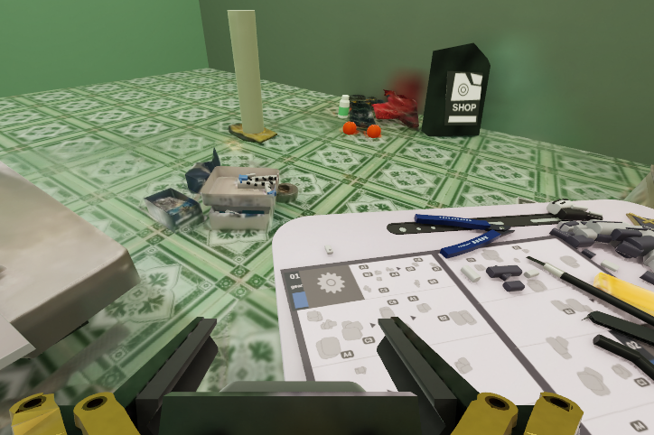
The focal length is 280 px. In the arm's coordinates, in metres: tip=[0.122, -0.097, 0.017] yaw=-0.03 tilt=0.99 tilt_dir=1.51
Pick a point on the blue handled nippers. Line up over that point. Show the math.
Blue handled nippers: at (451, 252)
Going straight down, the gripper lands at: (294, 371)
Error right in the picture ≈ 0.181 m
Error up in the picture ≈ 0.135 m
Picture right, in the arm's axes = (cos(yaw), sin(yaw)) = (cos(-0.03), sin(-0.03)) = (1.000, -0.030)
Picture up, in the arm's axes = (-sin(yaw), cos(yaw)) = (0.030, 1.000)
Move = error right × picture right + error up × picture up = 0.181 × (1.000, -0.030) + 0.135 × (0.030, 1.000) = (0.185, 0.130) m
Goal = tip + move = (0.122, -0.097) + (0.185, 0.130) = (0.307, 0.033) m
Length of the move = √(0.185² + 0.130²) = 0.226 m
Lined up already (within 0.02 m)? 0.226 ≥ 0.02, so no
